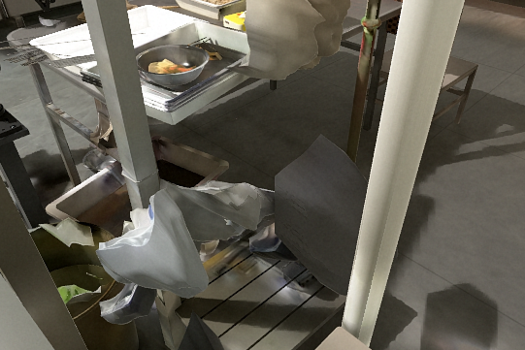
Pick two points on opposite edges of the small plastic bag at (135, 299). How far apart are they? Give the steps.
Physical size ≈ 10.5 cm
Edges: (101, 313), (157, 291)
Size in the image = sqrt((157 - 101)^2 + (313 - 291)^2) = 60 px
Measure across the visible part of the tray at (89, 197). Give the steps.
Physical size ≈ 8.0 cm
Edges: (80, 183), (94, 204)
Size in the image = sqrt((94 - 80)^2 + (204 - 183)^2) = 25 px
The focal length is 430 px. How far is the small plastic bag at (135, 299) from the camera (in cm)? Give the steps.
Depth = focal length * physical size / size in the image = 430 * 10.5 / 60 = 75.2 cm
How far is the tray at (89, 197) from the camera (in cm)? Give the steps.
Depth = focal length * physical size / size in the image = 430 * 8.0 / 25 = 137.6 cm
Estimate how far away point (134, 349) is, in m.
1.083
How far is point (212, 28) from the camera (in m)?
1.167
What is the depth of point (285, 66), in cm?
96.7
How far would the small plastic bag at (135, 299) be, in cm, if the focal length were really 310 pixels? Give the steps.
Depth = focal length * physical size / size in the image = 310 * 10.5 / 60 = 54.2 cm
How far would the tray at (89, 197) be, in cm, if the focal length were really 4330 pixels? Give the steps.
Depth = focal length * physical size / size in the image = 4330 * 8.0 / 25 = 1385.6 cm
